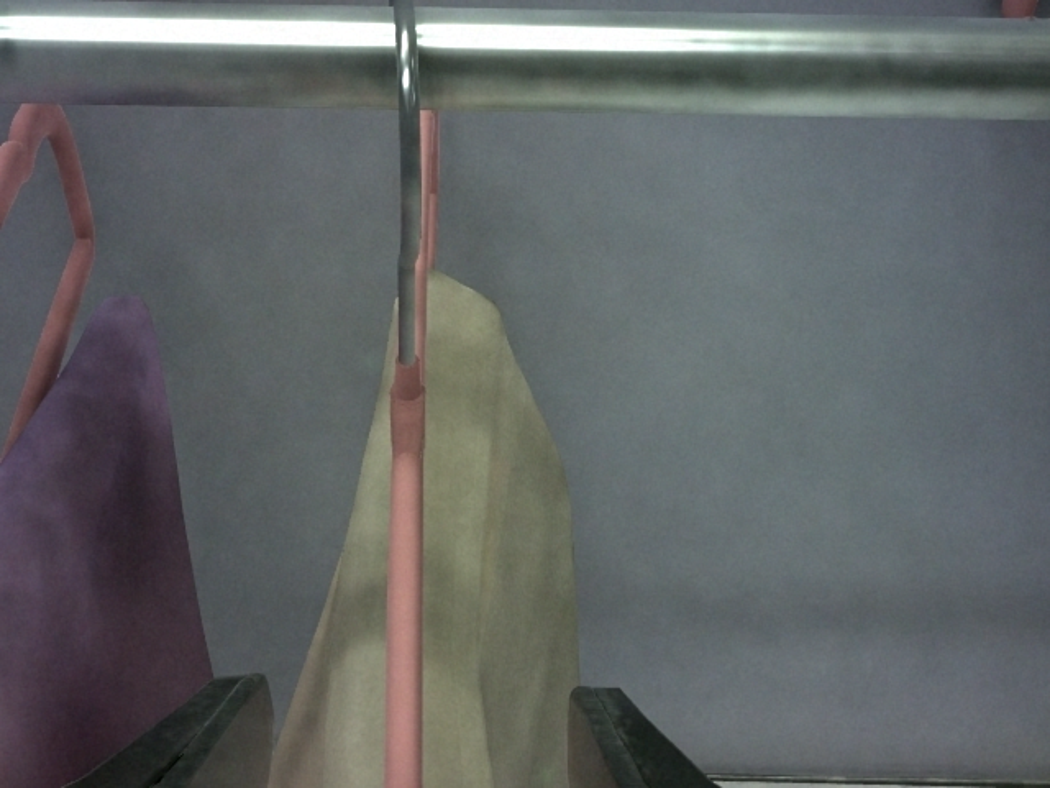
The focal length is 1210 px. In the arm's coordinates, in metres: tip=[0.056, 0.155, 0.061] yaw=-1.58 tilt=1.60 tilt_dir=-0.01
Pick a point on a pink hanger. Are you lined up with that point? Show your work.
Pink hanger: at (410, 739)
Going straight down, the gripper lands: below the picture
Gap right in the picture ~ -0.003 m
Gap up in the picture ~ 0.027 m
Picture right, in the arm's axes = (cos(yaw), sin(yaw)) = (cos(-1.58), sin(-1.58)) = (-0.009, -1.000)
Picture up, in the arm's axes = (-sin(yaw), cos(yaw)) = (1.000, -0.009)
Move = gap right * picture right + gap up * picture up = -0.003 * (-0.009, -1.000) + 0.027 * (1.000, -0.009) = (0.027, 0.003) m
Goal = tip + move = (0.056, 0.155) + (0.027, 0.003) = (0.083, 0.158) m
Length of the move = sqrt(0.027**2 + 0.003**2) = 0.027 m
Lined up (within 0.02 m)? 0.027 >= 0.02, so no
